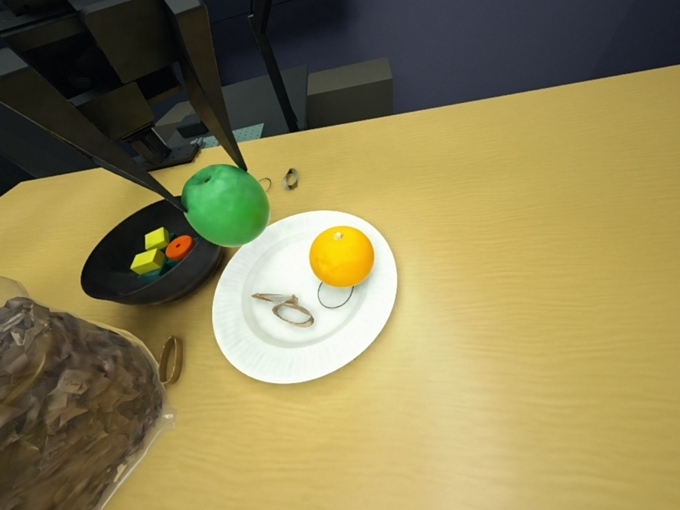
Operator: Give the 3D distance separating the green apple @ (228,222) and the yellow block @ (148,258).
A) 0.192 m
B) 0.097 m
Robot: A
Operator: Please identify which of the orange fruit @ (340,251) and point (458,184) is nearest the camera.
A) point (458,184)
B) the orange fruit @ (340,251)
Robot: B
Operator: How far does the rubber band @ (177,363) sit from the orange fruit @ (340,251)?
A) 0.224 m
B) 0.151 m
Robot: A
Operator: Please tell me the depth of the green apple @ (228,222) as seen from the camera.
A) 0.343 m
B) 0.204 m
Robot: B
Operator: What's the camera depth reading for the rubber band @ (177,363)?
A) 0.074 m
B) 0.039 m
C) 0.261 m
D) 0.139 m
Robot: C
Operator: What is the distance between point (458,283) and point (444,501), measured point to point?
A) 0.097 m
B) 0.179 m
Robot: B
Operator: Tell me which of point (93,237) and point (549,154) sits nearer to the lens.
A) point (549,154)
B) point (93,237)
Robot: A
